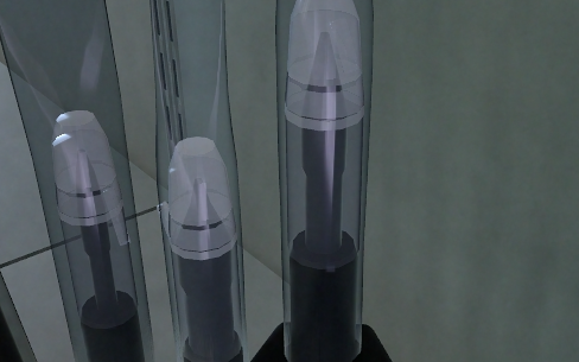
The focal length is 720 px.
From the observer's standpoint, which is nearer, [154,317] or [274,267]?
[154,317]

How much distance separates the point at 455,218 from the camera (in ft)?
0.66

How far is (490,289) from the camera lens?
0.20 m

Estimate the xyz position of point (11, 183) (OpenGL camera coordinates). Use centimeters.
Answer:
(-13.2, -0.1, -35.0)

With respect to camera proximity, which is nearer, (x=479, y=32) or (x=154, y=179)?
(x=479, y=32)

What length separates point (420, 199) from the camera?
0.686ft

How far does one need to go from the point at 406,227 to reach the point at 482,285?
0.03 m

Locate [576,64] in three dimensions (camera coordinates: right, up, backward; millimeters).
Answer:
(62, 25, -154)

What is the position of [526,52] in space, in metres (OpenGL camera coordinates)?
(0.054, 0.029, -0.163)

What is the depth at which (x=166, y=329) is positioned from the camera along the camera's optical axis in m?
0.26

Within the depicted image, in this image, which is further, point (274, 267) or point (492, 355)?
point (274, 267)

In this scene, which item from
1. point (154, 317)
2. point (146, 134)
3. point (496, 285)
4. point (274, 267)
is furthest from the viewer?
point (146, 134)

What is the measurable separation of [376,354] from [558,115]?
8.9 centimetres

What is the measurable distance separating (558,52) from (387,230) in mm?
88

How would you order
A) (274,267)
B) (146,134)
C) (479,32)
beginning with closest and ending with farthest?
(479,32) → (274,267) → (146,134)

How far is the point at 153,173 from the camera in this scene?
1.171 feet

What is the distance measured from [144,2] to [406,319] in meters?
0.17

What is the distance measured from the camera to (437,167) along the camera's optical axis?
0.20 metres

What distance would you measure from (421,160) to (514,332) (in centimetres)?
5.4

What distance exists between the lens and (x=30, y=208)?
0.33m

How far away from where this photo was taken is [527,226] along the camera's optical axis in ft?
0.59

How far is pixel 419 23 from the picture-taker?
186 mm

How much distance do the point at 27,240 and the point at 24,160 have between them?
2.88 inches
